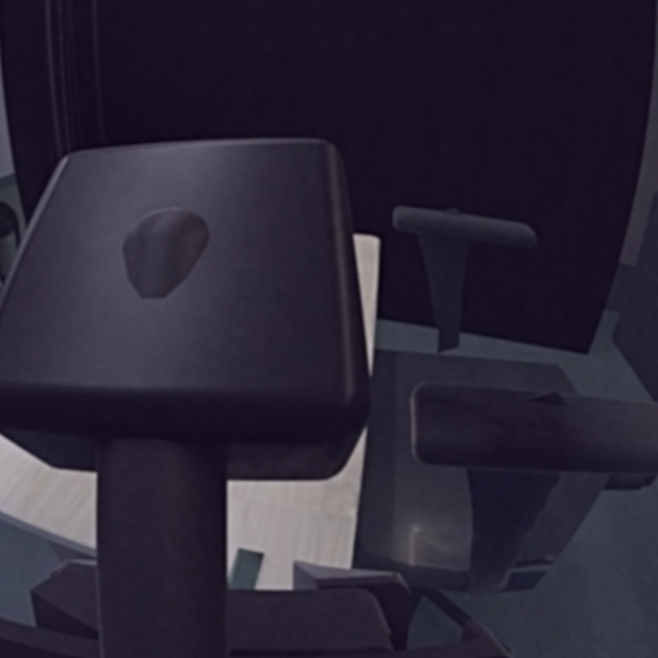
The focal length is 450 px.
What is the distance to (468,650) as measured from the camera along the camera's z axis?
0.189ft

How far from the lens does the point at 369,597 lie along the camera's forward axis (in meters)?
0.08

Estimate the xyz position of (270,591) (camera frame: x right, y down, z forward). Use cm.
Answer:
(-1.0, 5.2, 7.8)

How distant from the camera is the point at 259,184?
51 millimetres

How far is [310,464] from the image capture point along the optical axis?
45 mm

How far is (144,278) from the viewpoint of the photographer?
4.2 cm

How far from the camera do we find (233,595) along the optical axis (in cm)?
7.6

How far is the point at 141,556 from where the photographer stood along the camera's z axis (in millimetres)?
34

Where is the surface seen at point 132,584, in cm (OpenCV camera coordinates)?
(-1.7, 2.3, 3.3)

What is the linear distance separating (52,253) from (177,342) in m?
0.02

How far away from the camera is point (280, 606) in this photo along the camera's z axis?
7.4cm

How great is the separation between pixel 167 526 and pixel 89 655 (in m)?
0.04

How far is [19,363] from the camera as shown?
1.42 inches

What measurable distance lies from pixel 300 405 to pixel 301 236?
19 millimetres

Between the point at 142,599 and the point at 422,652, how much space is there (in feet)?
0.16

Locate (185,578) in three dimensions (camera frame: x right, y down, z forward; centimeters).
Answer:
(-1.2, 2.3, 3.5)

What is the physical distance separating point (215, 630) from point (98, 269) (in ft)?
0.13
